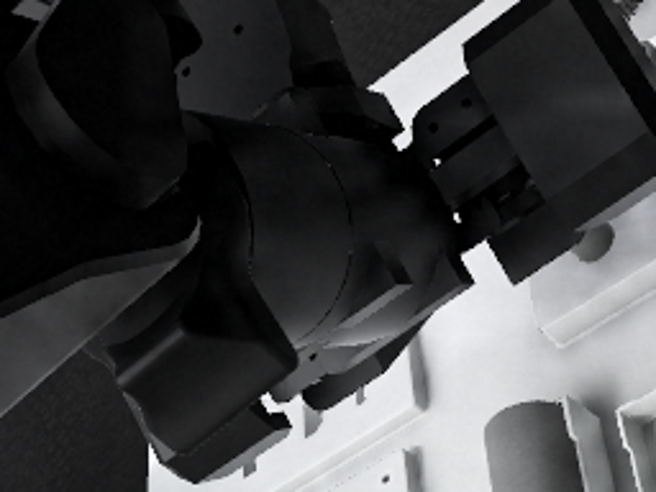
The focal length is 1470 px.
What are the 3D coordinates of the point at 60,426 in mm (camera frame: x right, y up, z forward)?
(-143, -97, 794)

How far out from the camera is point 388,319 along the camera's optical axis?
15.35 inches

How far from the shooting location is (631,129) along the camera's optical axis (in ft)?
1.237

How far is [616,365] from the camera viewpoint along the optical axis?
52.1 cm

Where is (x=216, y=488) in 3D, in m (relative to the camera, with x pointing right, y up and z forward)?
(-0.048, -0.105, 0.641)

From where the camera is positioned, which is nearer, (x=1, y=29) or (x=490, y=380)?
(x=1, y=29)

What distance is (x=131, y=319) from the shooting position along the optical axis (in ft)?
1.006

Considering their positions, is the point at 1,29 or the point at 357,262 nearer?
the point at 1,29

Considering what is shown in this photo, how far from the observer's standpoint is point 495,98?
395 millimetres

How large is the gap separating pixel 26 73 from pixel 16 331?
4.5 centimetres

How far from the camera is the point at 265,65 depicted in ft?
1.310

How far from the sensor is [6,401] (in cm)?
27.9

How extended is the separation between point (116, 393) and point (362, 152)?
41.7cm

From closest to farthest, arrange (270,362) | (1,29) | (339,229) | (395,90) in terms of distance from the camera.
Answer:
(1,29)
(270,362)
(339,229)
(395,90)

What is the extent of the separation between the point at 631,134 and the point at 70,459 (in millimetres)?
467

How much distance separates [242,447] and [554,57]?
148mm

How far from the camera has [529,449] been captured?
0.486m
